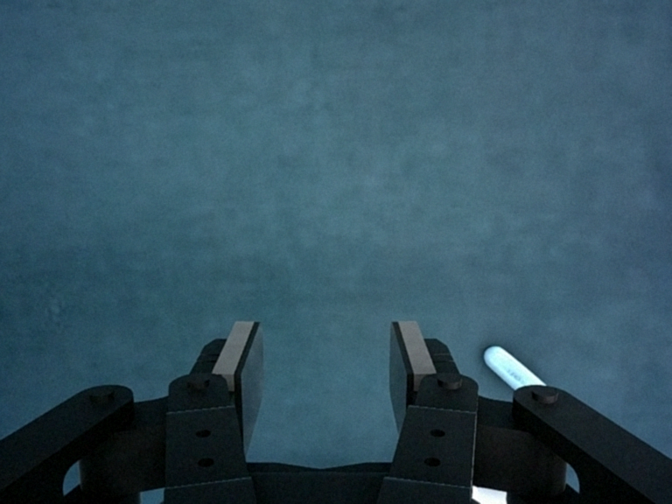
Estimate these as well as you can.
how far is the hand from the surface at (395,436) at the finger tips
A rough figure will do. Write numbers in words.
twenty-eight centimetres
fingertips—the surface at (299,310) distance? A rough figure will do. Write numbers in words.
twenty-four centimetres
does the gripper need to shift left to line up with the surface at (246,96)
yes
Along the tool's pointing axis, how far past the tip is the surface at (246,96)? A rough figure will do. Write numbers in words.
twenty-three centimetres
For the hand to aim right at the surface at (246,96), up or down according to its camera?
up
